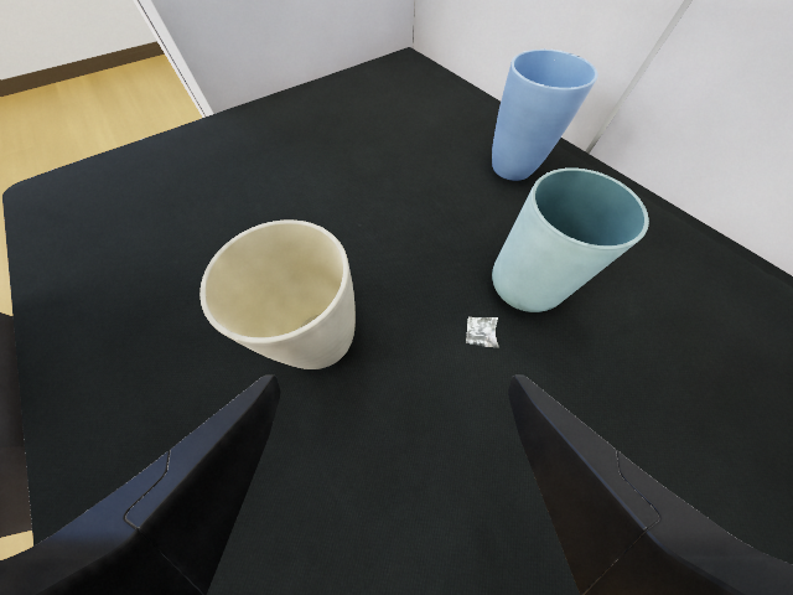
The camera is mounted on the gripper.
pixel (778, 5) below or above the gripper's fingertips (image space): above
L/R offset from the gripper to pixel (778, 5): right: 29cm
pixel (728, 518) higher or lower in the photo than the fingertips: lower
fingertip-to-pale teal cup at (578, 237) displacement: right: 15cm, up: 1cm, forward: 15cm
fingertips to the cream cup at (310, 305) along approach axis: 13cm
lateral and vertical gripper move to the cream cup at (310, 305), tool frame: left: 7cm, down: 4cm
